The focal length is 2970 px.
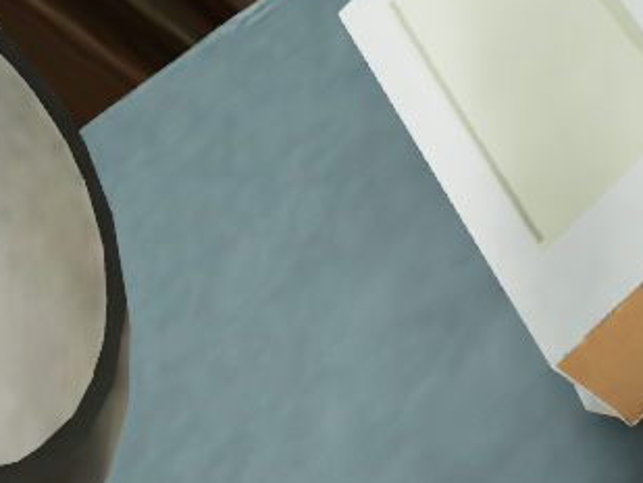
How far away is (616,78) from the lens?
89.9cm

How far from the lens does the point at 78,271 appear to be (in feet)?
1.27

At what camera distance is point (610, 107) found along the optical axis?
894 mm

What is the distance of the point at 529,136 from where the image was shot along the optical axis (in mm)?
913

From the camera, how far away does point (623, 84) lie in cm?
89.5

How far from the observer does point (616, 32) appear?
2.985 feet
